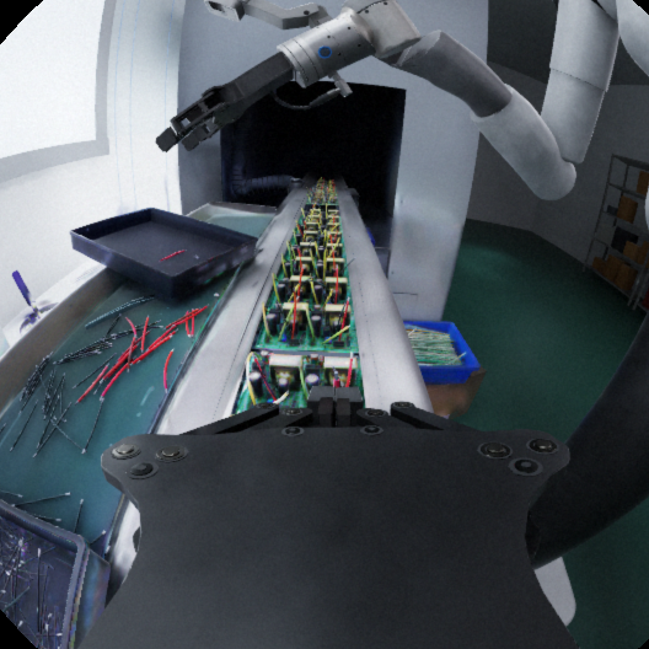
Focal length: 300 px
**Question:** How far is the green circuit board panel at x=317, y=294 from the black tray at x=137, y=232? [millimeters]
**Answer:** The black tray at x=137, y=232 lies at a distance from the green circuit board panel at x=317, y=294 of about 320 millimetres.

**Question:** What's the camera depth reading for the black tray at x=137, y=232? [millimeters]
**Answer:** Along the camera's viewing axis, the black tray at x=137, y=232 is 405 millimetres out.

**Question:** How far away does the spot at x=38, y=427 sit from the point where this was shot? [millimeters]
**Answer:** The range from the camera to the spot at x=38, y=427 is 146 millimetres.

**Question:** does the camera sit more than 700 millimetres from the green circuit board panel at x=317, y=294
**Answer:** No.

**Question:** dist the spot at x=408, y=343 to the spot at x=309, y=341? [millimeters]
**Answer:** Straight-line distance, the spot at x=408, y=343 to the spot at x=309, y=341: 93 millimetres.

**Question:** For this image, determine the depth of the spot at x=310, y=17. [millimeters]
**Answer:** As far as I can tell, the spot at x=310, y=17 is 196 millimetres from the camera.

